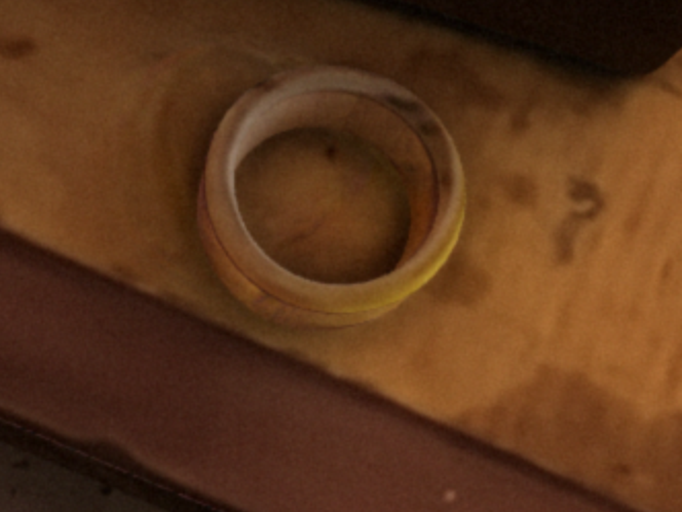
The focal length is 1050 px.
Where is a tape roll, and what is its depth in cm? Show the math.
Pixel: (261, 280)
Opposite edges: (224, 283), (428, 107)
Apparent size = √((428 − 224)² + (283 − 107)²) = 269 px
Actual size ≈ 4.8 cm
Depth = focal length × actual size / apparent size = 1050 × 4.8 / 269 = 18.7 cm
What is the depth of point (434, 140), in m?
0.188
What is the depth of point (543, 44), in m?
0.216
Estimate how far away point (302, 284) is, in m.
0.176
